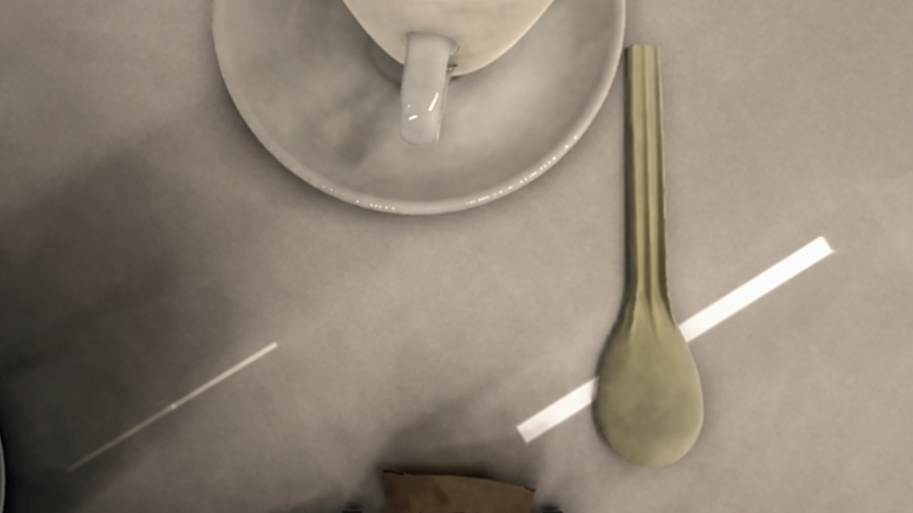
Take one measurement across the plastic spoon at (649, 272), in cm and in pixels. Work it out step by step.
Real size ≈ 14.4 cm
Edges: (649, 45), (649, 467)
Size in the image = 467 - 45 = 422 px
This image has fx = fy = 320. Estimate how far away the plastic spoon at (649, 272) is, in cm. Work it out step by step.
Depth = focal length * real size / size in the image = 320 * 14.4 / 422 = 10.9 cm
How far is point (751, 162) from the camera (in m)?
0.11
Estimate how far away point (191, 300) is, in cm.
11.1
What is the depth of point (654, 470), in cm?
11.0
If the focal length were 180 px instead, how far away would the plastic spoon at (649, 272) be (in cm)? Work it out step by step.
Depth = focal length * real size / size in the image = 180 * 14.4 / 422 = 6.1 cm
